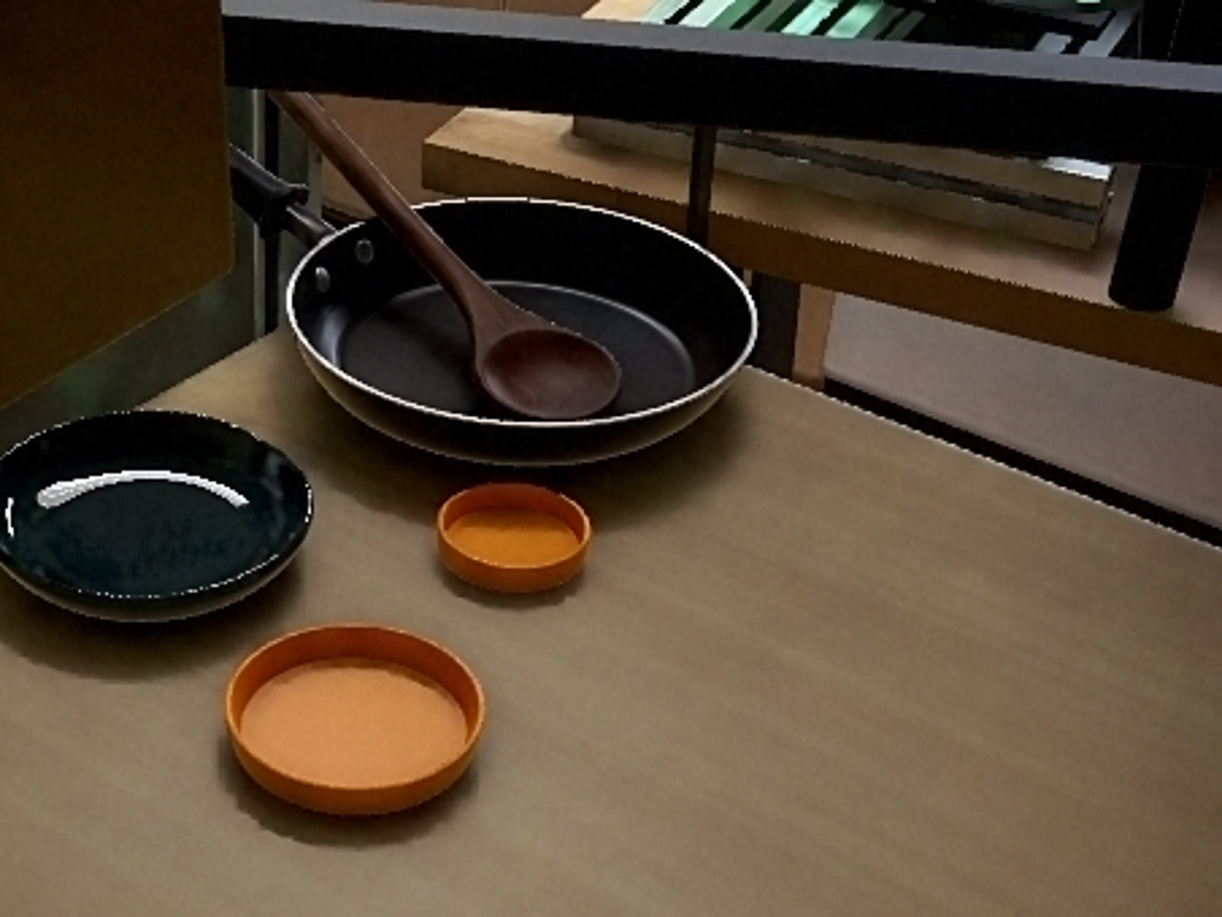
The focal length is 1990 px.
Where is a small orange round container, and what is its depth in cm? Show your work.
Location: (523, 531)
Opposite edges: (437, 536), (588, 536)
Apparent size = 588 - 437 = 151 px
Real size ~ 6.0 cm
Depth = focal length * real size / apparent size = 1990 * 6.0 / 151 = 79.1 cm
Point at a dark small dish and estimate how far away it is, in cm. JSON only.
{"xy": [141, 507], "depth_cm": 79.1}
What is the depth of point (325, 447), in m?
0.84
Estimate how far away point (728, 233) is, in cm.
100.3
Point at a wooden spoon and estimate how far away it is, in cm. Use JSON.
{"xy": [560, 382], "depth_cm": 86.1}
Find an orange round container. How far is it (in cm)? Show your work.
Location: (314, 688)
Opposite edges: (227, 719), (483, 719)
Apparent size = 483 - 227 = 256 px
Real size ~ 8.7 cm
Depth = focal length * real size / apparent size = 1990 * 8.7 / 256 = 67.6 cm
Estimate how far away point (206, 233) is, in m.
0.44
